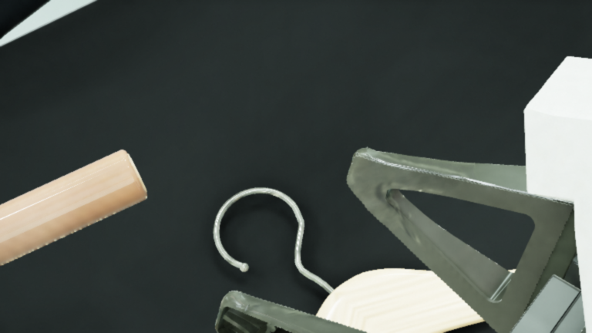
* **the brown wooden coat stand at (85, 206) z distance from camera:** 0.72 m
* **Euclidean the brown wooden coat stand at (85, 206)–pixel (504, 41):** 0.64 m
* **pixel (436, 326) range from camera:** 1.24 m
